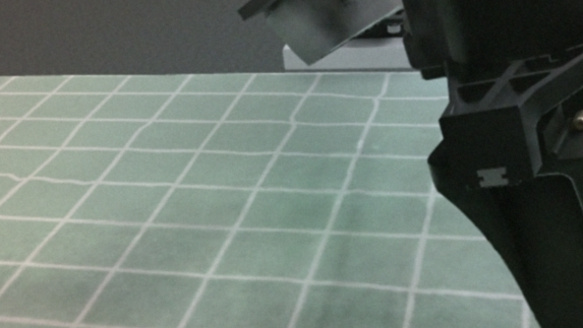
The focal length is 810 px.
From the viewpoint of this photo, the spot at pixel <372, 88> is 53.6 cm away.
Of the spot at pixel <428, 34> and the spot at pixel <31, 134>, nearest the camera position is the spot at pixel <428, 34>.
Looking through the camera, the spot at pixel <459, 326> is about 32.4 cm away.
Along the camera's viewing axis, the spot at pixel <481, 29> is 22.6 cm out.
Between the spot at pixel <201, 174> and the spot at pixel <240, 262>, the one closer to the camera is the spot at pixel <240, 262>.
